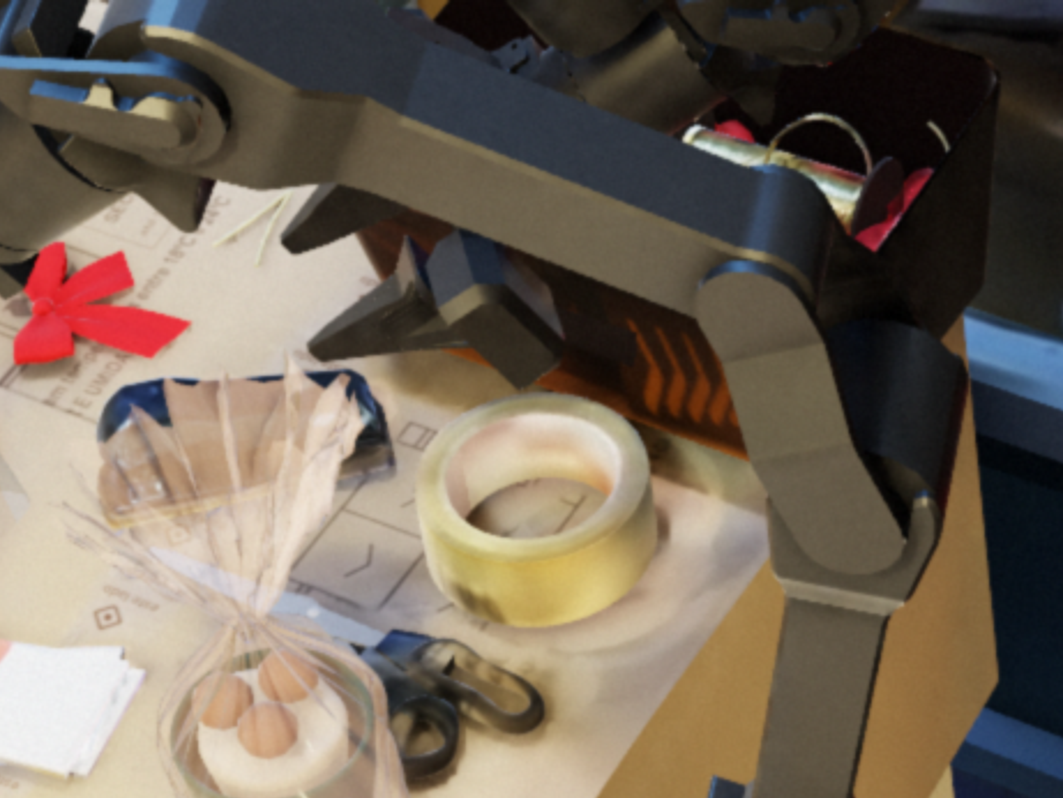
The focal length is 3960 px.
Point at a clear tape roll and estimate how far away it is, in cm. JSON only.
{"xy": [621, 529], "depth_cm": 173.5}
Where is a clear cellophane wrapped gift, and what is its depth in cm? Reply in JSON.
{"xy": [220, 499], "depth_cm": 153.4}
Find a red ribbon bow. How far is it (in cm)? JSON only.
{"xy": [114, 275], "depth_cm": 192.4}
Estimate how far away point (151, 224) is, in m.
1.949
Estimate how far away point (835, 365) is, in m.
1.223
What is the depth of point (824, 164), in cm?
186.6
